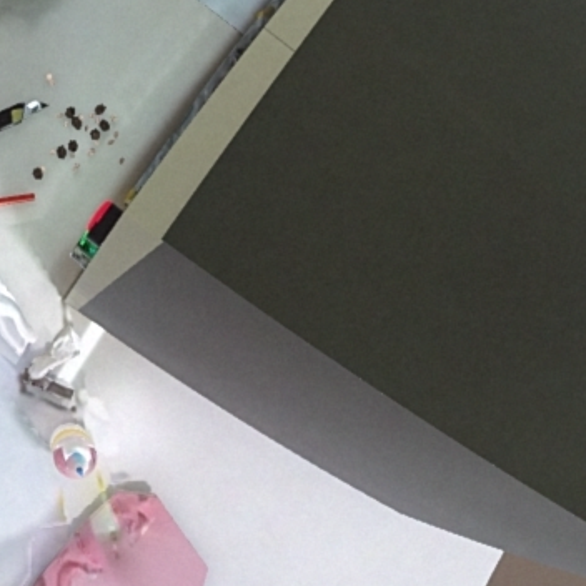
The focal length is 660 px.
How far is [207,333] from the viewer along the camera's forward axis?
0.937ft

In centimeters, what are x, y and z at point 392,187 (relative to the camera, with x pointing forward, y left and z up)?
(21.8, -3.3, 3.5)

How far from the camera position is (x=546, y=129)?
0.817 ft

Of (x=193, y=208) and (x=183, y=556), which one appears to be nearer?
(x=193, y=208)

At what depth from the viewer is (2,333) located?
1.775ft

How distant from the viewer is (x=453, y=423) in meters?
0.220

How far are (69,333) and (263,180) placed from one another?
1.375 feet

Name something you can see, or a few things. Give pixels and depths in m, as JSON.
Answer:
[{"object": "large dark box", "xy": [380, 283], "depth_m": 0.213}]

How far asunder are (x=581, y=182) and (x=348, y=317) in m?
0.123

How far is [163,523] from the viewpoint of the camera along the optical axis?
570mm

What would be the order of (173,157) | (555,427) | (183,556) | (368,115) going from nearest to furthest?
1. (173,157)
2. (368,115)
3. (555,427)
4. (183,556)

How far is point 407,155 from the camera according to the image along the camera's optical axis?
0.726 feet

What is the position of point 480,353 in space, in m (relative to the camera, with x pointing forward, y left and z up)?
(0.226, -0.065, -0.022)

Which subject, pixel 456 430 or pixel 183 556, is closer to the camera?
pixel 456 430

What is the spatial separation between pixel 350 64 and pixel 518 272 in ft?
0.321

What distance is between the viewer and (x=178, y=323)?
0.305m

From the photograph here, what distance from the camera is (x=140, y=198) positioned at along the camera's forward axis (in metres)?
0.187

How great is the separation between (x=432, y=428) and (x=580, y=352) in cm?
7.3
